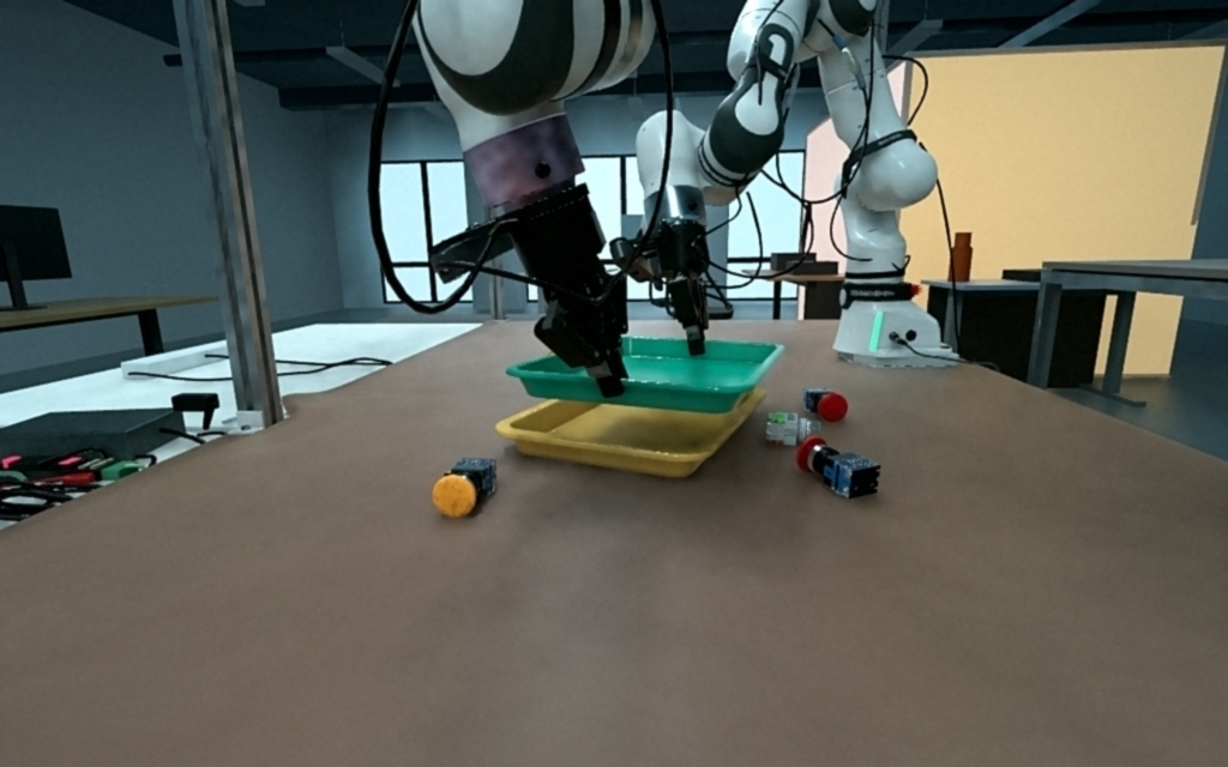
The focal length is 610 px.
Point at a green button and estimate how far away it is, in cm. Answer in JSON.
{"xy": [781, 434], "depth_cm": 73.1}
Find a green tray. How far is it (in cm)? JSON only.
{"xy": [717, 376], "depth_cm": 71.8}
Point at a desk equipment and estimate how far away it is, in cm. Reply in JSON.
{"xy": [100, 438], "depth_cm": 72.3}
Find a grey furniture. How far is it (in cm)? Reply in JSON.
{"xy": [1169, 277], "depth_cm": 130.3}
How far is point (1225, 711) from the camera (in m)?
0.31
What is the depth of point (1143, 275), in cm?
137.7
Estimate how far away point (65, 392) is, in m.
1.11
